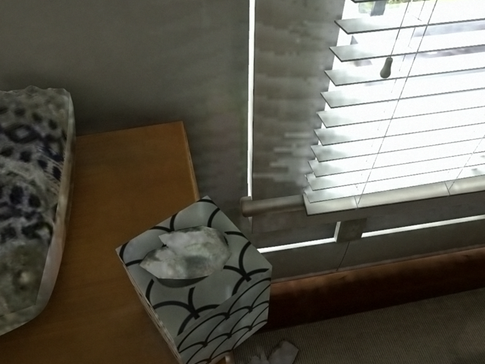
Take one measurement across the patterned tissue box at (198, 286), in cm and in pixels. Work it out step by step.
Physical size: about 12.8 cm
Edge pixels: (150, 317), (257, 250)
Size in the image = sqrt((257 - 150)^2 + (317 - 250)^2) = 126 px
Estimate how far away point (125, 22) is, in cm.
59.7
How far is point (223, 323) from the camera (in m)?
0.38
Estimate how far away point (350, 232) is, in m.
1.17
